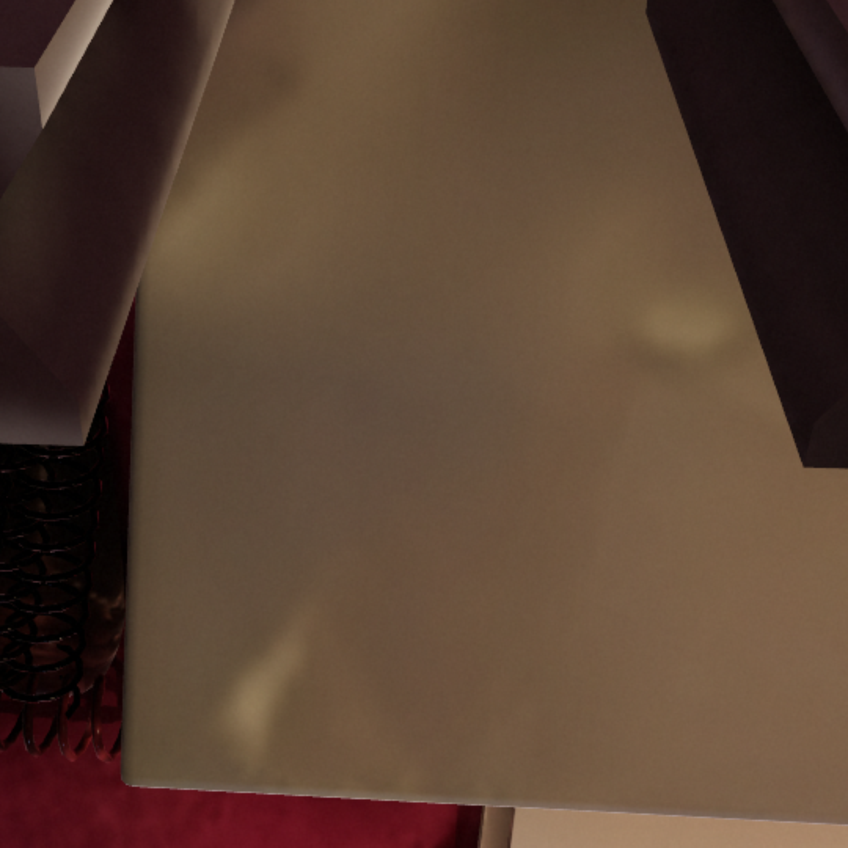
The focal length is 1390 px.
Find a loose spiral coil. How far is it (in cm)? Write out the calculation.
Position in the image: (62, 517)
Edges: (19, 544), (95, 552)
Size in the image = √((95 - 19)² + (552 - 544)²) = 76 px
Physical size ≈ 1.3 cm
Distance from the camera = focal length · physical size / size in the image = 1390 · 1.3 / 76 = 23.8 cm
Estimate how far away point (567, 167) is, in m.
0.184
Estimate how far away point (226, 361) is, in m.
0.187
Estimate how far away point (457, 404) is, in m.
0.189
